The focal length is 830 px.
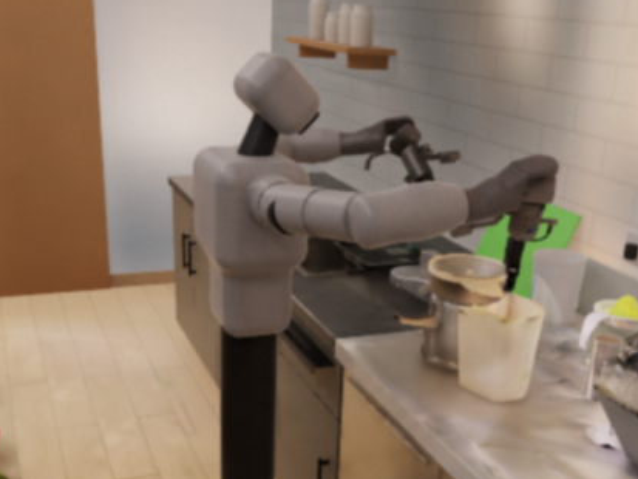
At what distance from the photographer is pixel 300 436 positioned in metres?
2.52

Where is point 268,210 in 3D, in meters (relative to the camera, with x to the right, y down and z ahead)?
(-0.089, -0.049, 1.577)

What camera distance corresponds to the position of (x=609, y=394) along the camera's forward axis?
56.57 inches

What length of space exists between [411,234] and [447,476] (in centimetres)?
58.6

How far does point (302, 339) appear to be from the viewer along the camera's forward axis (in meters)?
2.37

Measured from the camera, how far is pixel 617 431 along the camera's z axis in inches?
60.25

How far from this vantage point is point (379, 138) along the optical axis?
2202 millimetres

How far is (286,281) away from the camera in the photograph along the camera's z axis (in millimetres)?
1805

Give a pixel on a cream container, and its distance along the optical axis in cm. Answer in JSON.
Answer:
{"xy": [504, 329], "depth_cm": 174.6}

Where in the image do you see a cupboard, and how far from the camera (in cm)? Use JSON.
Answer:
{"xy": [308, 447], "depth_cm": 245.5}

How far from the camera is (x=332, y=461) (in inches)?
89.17

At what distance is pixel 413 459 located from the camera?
1790 mm

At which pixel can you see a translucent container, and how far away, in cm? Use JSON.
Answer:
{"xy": [555, 278], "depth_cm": 222.6}

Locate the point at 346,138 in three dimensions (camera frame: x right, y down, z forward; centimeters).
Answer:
(8.1, -25.9, 221.8)
